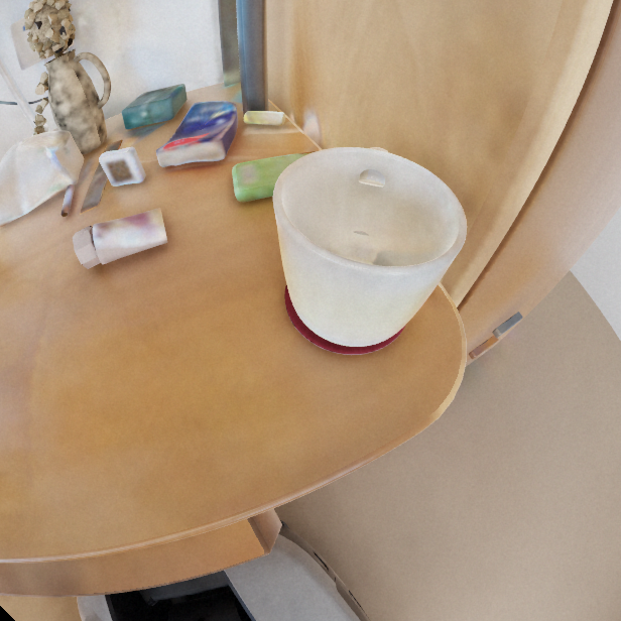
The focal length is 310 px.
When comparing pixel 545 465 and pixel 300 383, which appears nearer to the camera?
pixel 300 383

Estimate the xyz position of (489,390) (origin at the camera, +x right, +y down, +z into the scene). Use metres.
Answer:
(0.612, 0.284, 0.916)

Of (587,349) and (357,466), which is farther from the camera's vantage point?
(587,349)

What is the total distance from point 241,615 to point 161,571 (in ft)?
1.81

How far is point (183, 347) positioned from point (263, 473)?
0.295ft

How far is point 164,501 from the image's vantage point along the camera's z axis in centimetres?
13.5

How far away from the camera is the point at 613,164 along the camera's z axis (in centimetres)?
16.9

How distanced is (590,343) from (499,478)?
81.4 centimetres

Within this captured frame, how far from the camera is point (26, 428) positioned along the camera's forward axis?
14.3 centimetres

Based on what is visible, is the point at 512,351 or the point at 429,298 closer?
the point at 429,298

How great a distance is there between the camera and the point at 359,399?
16.9 centimetres

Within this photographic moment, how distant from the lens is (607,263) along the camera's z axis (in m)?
0.98

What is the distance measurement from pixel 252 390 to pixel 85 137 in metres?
0.40

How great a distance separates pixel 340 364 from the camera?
0.18 meters

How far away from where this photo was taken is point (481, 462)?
79.6 cm

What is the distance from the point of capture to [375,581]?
62.6 cm

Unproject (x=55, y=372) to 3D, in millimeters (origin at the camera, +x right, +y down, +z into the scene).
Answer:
(-183, 47, 166)
